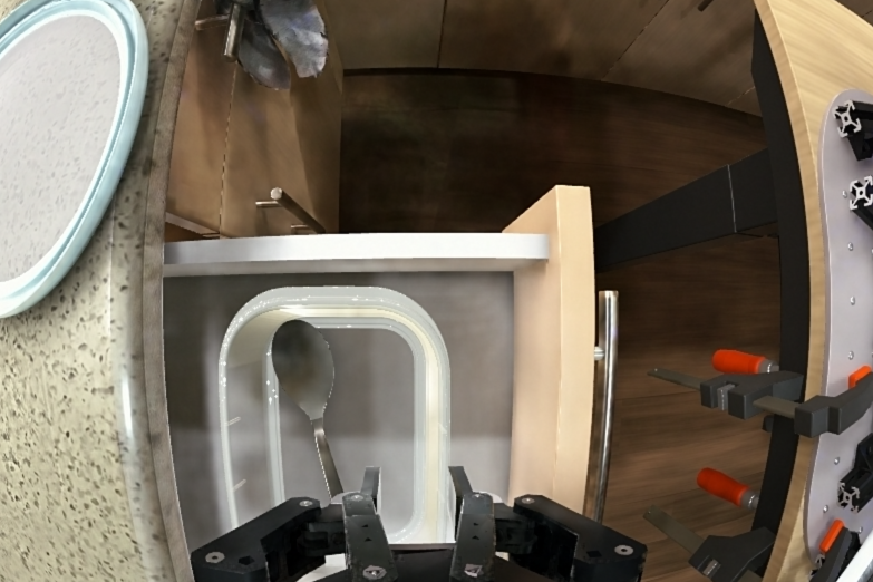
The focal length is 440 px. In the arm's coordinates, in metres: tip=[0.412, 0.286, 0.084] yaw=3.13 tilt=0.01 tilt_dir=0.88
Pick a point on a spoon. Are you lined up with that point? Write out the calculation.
Spoon: at (297, 370)
Spot straight below the gripper: (412, 437)
Offset right in the picture: about -0.076 m
Offset up in the picture: about 0.045 m
Picture right, in the arm's axes = (cos(yaw), sin(yaw)) = (cos(3.13), sin(3.13)) = (-1.000, 0.012)
Picture up, in the arm's axes = (-sin(yaw), cos(yaw)) = (-0.012, -1.000)
Move = offset right * picture right + offset up * picture up = -0.076 * (-1.000, 0.012) + 0.045 * (-0.012, -1.000) = (0.075, -0.046) m
New position = tip + move = (0.412, 0.286) + (0.075, -0.046) = (0.487, 0.240) m
Distance to move = sqrt(0.075^2 + (-0.046)^2) = 0.088 m
Lined up (within 0.02 m)? 0.088 >= 0.02, so no
